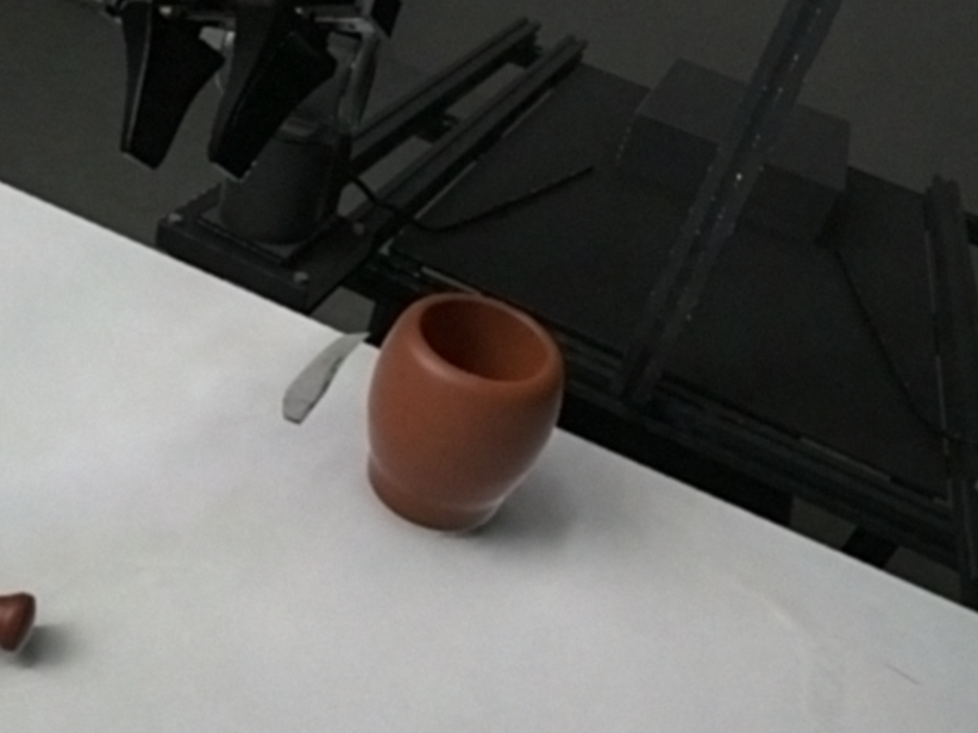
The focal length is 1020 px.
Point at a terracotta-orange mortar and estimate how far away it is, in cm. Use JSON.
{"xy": [433, 457], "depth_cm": 52.0}
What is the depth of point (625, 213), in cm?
104.2
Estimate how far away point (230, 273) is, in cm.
71.7
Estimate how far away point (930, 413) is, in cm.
86.1
